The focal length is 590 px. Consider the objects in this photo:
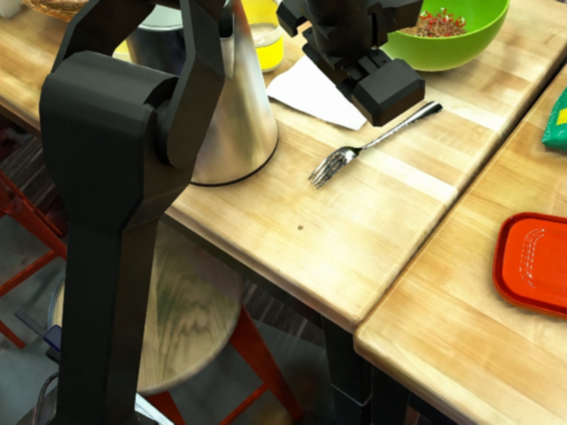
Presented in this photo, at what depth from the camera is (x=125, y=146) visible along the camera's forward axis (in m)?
0.293

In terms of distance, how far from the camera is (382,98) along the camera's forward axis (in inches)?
21.12

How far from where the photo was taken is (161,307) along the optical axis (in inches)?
38.84

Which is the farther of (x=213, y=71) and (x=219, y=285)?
(x=219, y=285)

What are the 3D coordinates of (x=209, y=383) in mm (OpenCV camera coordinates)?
(-197, 458, 1575)

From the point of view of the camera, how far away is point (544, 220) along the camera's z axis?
63.2cm

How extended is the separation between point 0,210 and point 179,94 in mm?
1606

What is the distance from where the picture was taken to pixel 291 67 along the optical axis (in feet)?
2.729

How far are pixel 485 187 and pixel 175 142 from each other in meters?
0.470

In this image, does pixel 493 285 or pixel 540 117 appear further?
pixel 540 117

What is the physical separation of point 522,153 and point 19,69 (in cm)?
73.0

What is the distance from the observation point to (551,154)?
0.689 meters

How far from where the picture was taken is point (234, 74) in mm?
614

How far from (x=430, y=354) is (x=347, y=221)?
177 millimetres

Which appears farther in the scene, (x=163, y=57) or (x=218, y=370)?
(x=218, y=370)

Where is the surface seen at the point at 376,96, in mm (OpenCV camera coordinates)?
(86, -108, 539)

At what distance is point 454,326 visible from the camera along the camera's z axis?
0.579 meters
